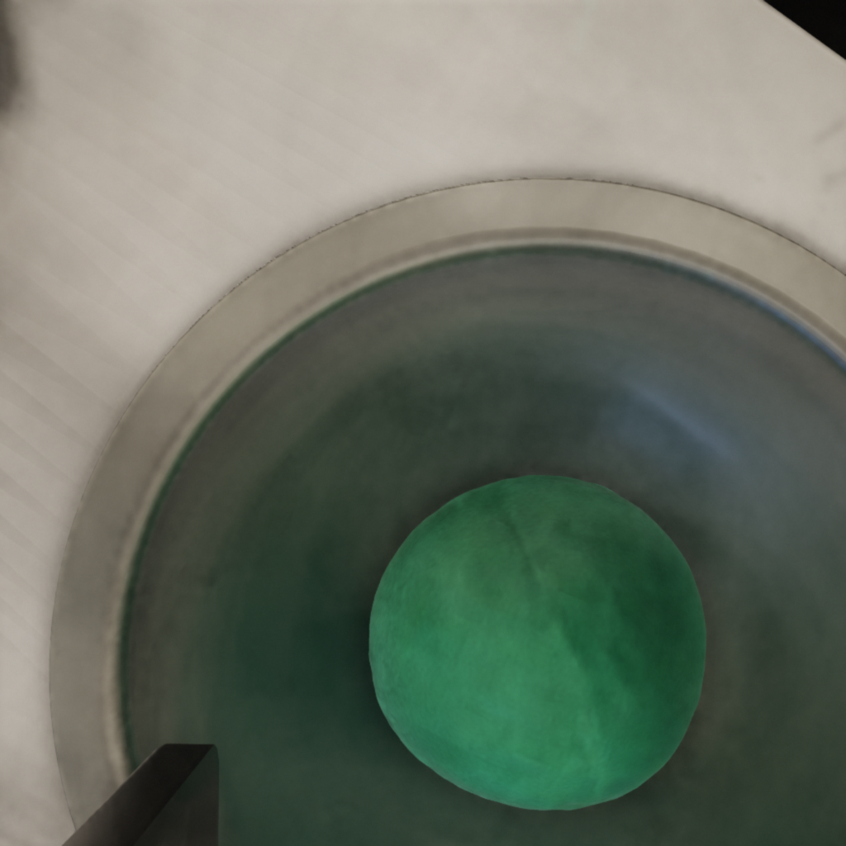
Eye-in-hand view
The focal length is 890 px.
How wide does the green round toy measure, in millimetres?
62 millimetres
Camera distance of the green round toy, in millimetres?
147 millimetres
